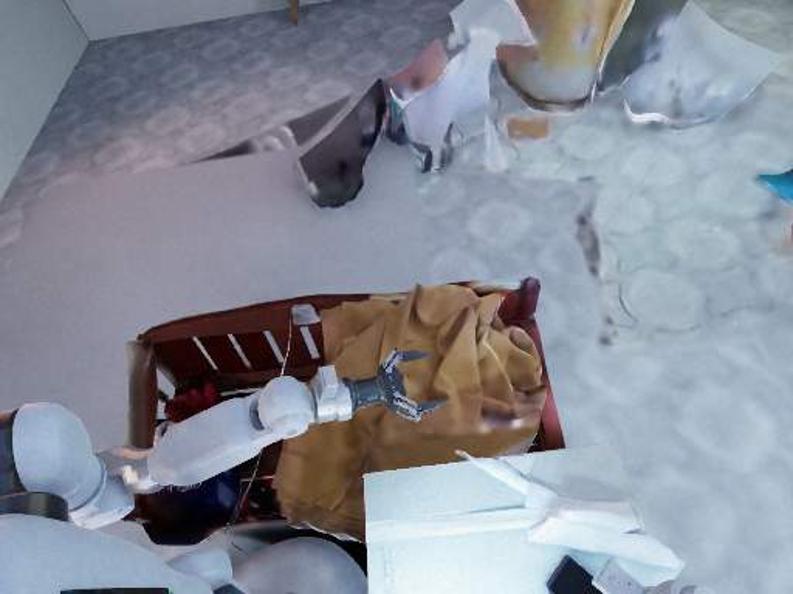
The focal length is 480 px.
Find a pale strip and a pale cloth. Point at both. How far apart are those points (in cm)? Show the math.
Pale strip: pixel (490, 520), depth ≈ 94.5 cm
Pale cloth: pixel (598, 526), depth ≈ 91.7 cm
Offset in the image plane ≈ 20.3 cm
Depth offset = 94.5 - 91.7 = 2.8 cm
Total distance = sqrt(offset in the image plane^2 + depth offset^2) = sqrt(20.3^2 + 2.8^2) = 20.5 cm
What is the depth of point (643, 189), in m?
2.341
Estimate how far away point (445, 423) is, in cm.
124.5
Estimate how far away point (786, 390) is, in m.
1.716
